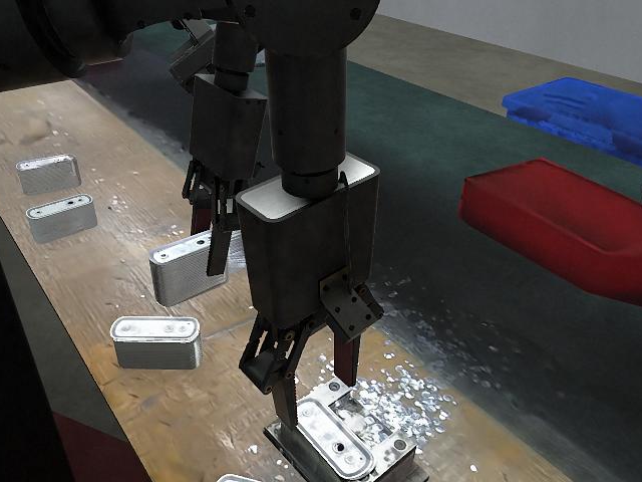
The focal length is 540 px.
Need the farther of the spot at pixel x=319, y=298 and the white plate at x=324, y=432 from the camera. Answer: The white plate at x=324, y=432
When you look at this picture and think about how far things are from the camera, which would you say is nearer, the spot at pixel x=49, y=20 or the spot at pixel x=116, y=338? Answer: The spot at pixel x=49, y=20
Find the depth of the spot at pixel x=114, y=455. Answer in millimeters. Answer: 1311 mm
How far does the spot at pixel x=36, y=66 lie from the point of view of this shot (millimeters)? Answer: 241 mm
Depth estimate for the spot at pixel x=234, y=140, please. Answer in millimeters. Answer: 579 mm
